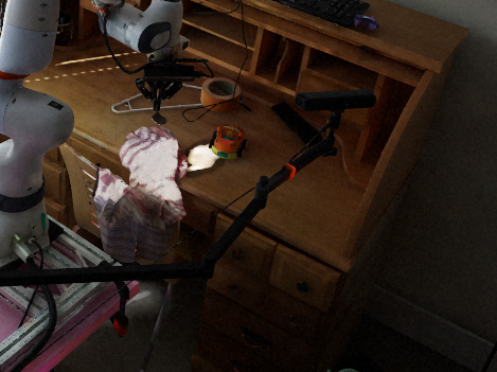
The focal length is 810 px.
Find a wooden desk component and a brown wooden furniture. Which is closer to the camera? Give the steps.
Wooden desk component: at (408, 74), depth ≈ 198.7 cm
Brown wooden furniture: at (238, 338), depth ≈ 233.2 cm
Compare the depths: 198.7 < 233.2
Closer to the camera: wooden desk component
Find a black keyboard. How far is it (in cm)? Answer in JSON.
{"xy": [335, 2], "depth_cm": 211.1}
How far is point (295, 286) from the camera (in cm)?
207.9
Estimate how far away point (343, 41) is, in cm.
207.8
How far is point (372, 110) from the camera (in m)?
2.15
